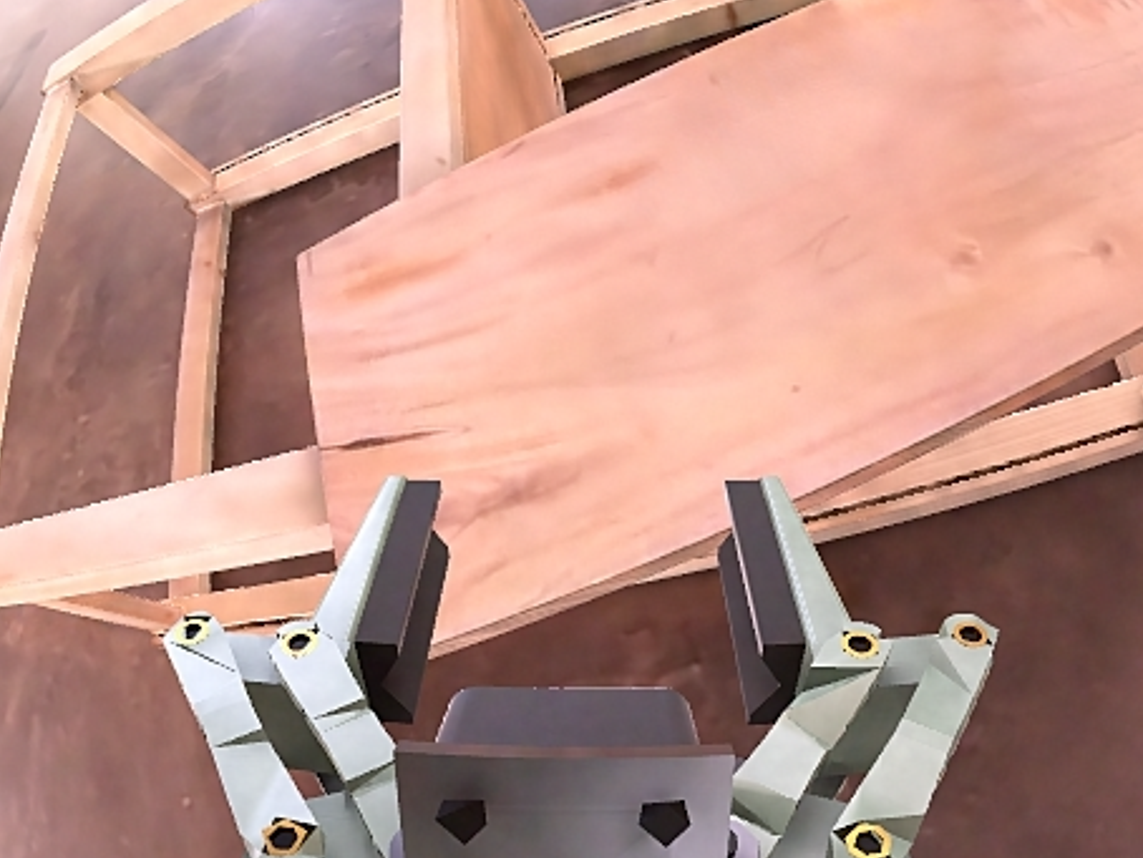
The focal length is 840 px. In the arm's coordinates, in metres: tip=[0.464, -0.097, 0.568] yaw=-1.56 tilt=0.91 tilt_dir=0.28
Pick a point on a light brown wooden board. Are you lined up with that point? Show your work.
Light brown wooden board: pixel (872, 315)
Going straight down, the gripper lands at: (792, 644)
Offset right in the image ~ 0.075 m
Offset up in the image ~ 0.109 m
Image right, in the arm's axes = (cos(yaw), sin(yaw)) = (cos(-1.56), sin(-1.56)) = (0.011, -1.000)
Image up, in the arm's axes = (-sin(yaw), cos(yaw)) = (1.000, 0.011)
Move = offset right * image right + offset up * image up = 0.075 * (0.011, -1.000) + 0.109 * (1.000, 0.011) = (0.110, -0.074) m
New position = tip + move = (0.464, -0.097) + (0.110, -0.074) = (0.574, -0.171) m
Distance to move = sqrt(0.110**2 + (-0.074)**2) = 0.133 m
Lined up (within 0.02 m)? 0.133 >= 0.02, so no
